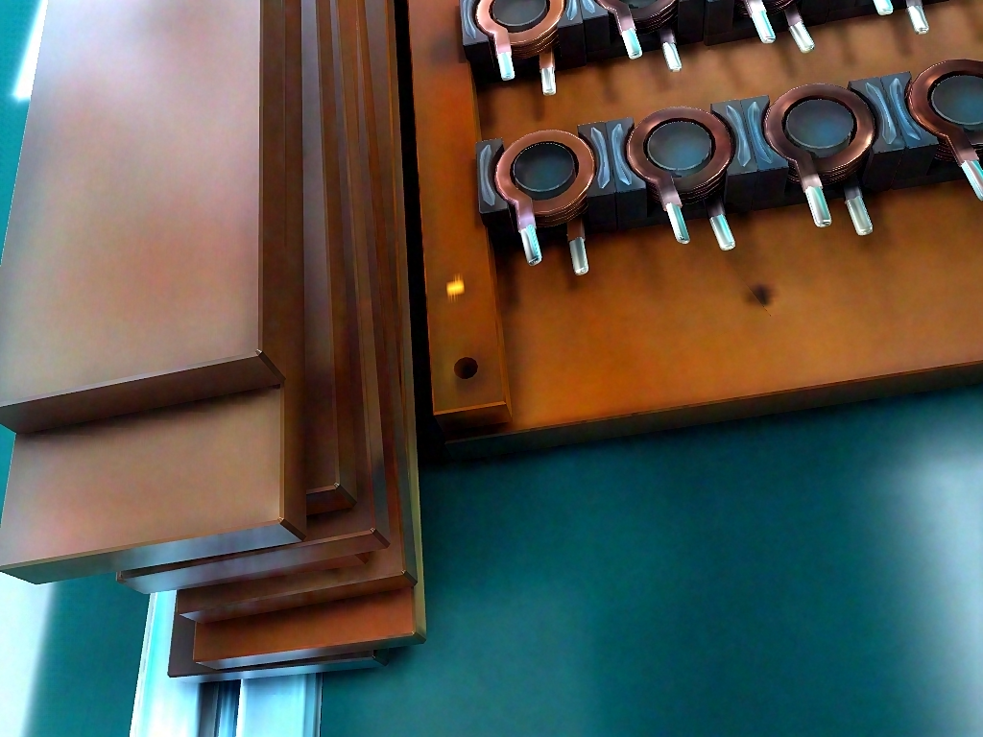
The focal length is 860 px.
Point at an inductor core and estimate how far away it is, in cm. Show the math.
Location: (581, 184)
Edges: (480, 215), (616, 194)
Size in pixels = sqrt((616 - 480)^2 + (215 - 194)^2) = 138 px
True size: about 3.3 cm
Distance = focal length * true size / size in pixels = 860 * 3.3 / 138 = 20.6 cm
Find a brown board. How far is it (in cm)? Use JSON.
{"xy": [402, 620], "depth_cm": 17.1}
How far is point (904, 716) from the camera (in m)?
0.168
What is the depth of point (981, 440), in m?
0.189
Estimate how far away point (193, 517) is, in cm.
12.9
